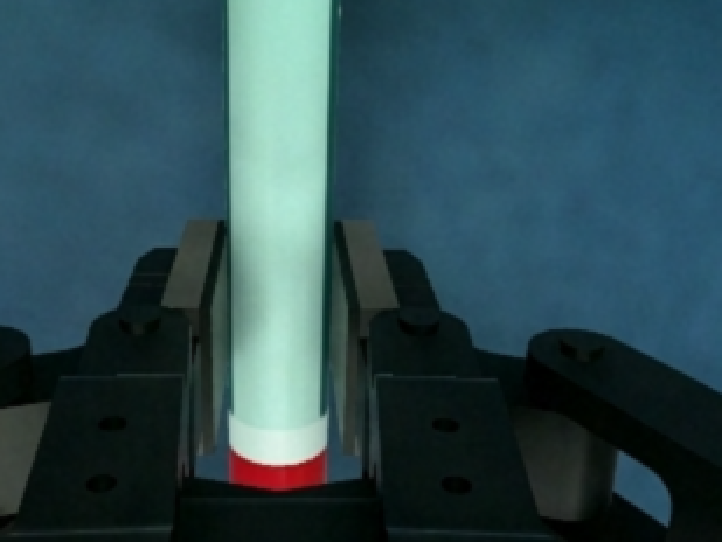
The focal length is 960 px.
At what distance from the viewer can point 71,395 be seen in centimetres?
8.9

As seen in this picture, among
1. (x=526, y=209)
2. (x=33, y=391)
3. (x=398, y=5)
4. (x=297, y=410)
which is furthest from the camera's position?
(x=526, y=209)

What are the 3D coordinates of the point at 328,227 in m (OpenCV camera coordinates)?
(-0.005, -0.007, 0.147)

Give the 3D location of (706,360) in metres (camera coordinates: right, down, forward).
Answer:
(0.086, 0.022, 0.247)

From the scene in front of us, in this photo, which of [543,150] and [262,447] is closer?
[262,447]

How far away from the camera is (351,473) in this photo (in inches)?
9.88

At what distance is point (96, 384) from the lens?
9.1cm

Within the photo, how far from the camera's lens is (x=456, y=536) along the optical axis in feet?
0.23

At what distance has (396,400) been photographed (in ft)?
0.30

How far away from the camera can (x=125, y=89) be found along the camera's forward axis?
20.8 centimetres

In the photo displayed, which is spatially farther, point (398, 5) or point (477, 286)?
point (477, 286)

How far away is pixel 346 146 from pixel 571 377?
0.393ft

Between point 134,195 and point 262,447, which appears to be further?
point 134,195

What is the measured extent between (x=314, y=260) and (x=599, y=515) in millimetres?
55

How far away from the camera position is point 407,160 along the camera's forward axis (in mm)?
220

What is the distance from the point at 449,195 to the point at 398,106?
2.4 cm

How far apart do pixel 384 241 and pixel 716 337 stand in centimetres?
8.7

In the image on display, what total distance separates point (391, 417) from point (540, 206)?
147mm

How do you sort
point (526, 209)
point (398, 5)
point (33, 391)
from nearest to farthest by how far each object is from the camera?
point (33, 391) → point (398, 5) → point (526, 209)

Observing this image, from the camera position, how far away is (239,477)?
0.16 meters

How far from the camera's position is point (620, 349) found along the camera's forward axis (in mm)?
114

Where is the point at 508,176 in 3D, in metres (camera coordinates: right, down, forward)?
(0.034, -0.022, 0.223)

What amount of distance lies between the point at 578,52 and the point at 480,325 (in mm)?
68
